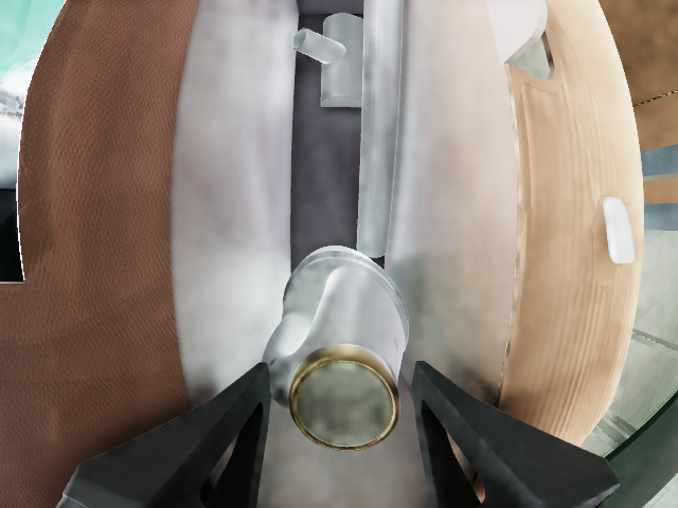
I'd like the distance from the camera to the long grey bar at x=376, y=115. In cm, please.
18.8
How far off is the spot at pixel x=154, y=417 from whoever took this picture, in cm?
5.8
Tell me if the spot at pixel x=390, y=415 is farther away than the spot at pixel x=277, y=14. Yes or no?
no
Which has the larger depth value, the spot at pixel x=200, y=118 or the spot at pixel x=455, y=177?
spot at pixel x=455, y=177
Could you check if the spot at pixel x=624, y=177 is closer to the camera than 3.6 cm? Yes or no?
no
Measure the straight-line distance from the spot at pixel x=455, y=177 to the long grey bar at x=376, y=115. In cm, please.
10.6
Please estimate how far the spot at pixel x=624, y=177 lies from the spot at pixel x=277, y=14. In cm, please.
21.5
